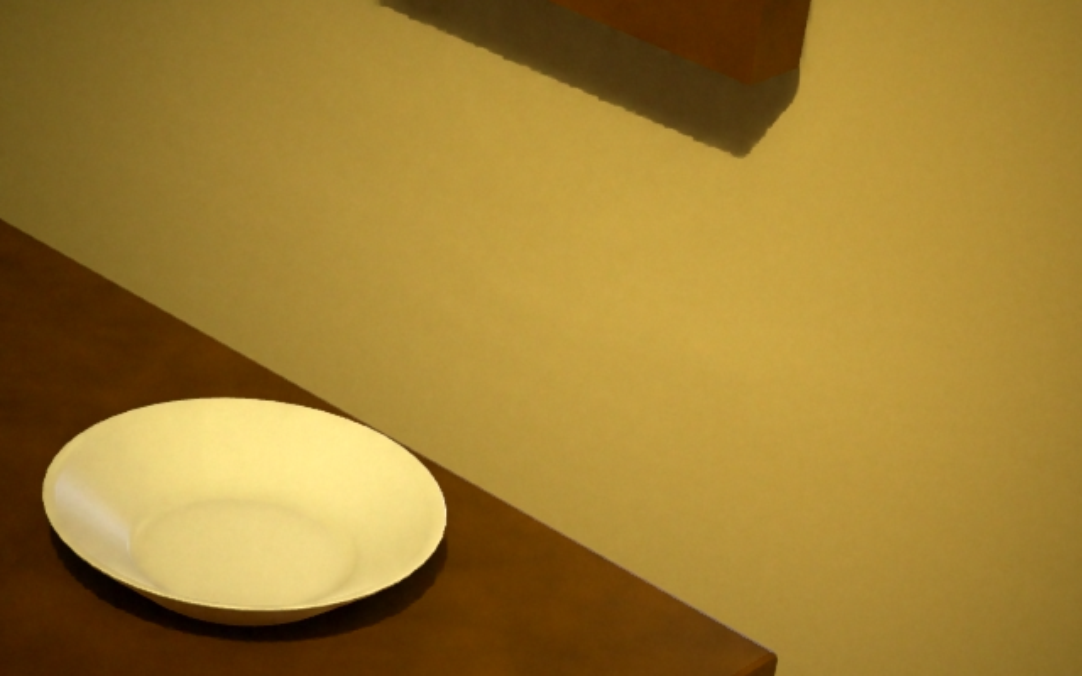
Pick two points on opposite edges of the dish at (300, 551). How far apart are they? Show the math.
True size ≈ 17.5 cm
Edge pixels: (46, 511), (445, 511)
Size in pixels = 445 − 46 = 399 px
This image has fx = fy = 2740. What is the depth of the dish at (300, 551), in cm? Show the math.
Distance from the camera = focal length × true size / size in pixels = 2740 × 17.5 / 399 = 120.2 cm
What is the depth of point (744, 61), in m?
1.128
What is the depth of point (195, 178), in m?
1.478
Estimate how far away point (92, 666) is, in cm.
113.9
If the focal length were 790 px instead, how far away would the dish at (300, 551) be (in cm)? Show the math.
Distance from the camera = focal length × true size / size in pixels = 790 × 17.5 / 399 = 34.6 cm
